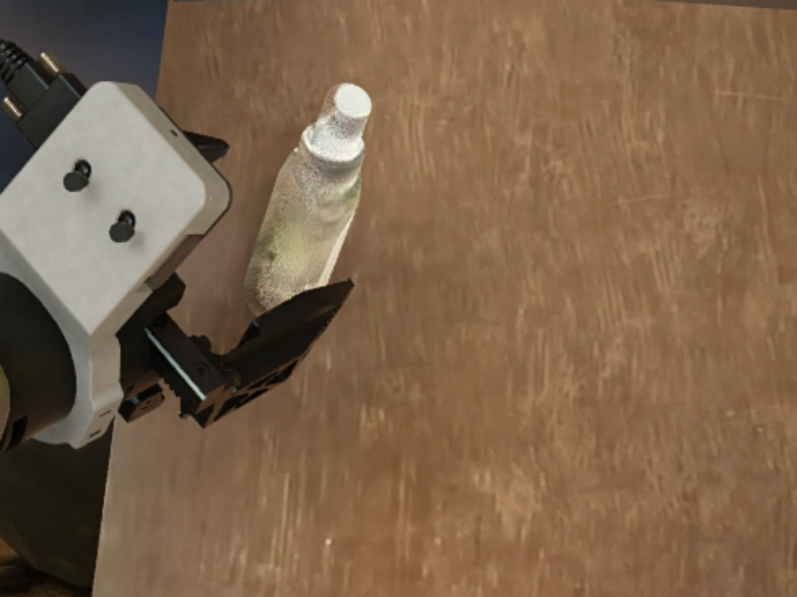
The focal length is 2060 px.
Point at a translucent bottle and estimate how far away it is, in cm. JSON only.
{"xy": [295, 210], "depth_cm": 67.1}
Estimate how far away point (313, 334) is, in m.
0.647
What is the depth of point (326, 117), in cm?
63.6
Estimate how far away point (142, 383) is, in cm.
61.9
